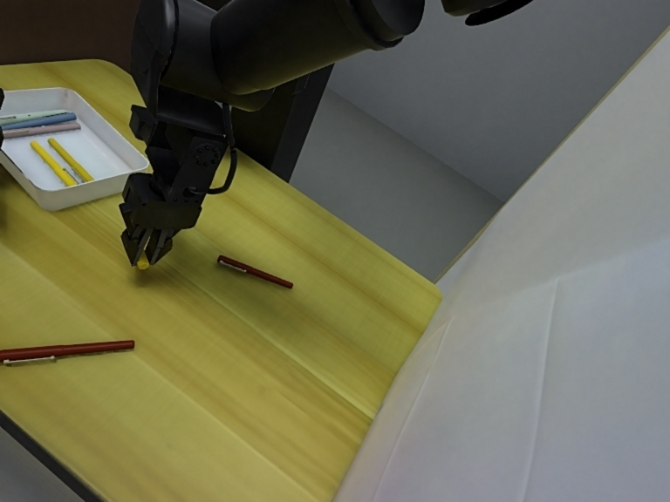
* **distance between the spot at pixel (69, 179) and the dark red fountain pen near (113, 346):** 32.7 centimeters
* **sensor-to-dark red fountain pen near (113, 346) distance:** 48.8 centimeters
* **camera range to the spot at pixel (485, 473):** 21.9 centimeters
